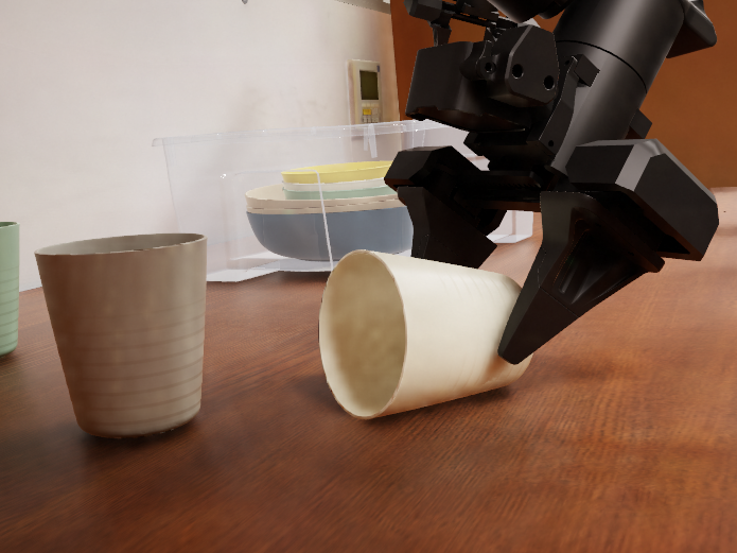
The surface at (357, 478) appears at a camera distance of 343 mm.
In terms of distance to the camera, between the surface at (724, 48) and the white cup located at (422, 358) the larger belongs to the surface at (724, 48).
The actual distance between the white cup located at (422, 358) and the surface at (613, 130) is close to 152 mm.
